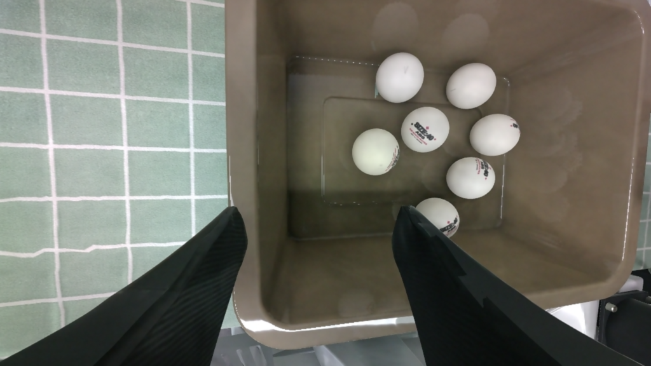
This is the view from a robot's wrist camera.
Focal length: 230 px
Only counting the approach direction, the white table tennis ball seen at [399, 72] is forward of the fingertip plane by 13.2 cm.
Horizontally, the white table tennis ball seen at [399, 72] is offset from the gripper to the right.
Measured sideways from the fingers, the position of the spot at [253, 108] is 3.5 cm left.
The forward distance from the fingertips along the approach axis to the spot at [306, 29] is 13.8 cm.
The left-right offset of the spot at [306, 29] with respect to the end effector is 1.3 cm left.
Ignoring sideways offset, the spot at [94, 0] is ahead of the fingertips along the approach axis by 14.6 cm.
